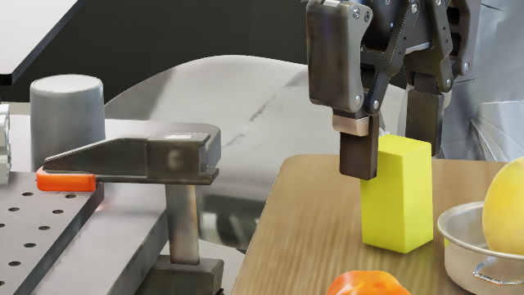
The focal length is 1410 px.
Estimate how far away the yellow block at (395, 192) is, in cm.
81.9
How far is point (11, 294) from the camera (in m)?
0.689
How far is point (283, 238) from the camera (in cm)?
84.3
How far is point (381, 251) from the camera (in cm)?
82.4
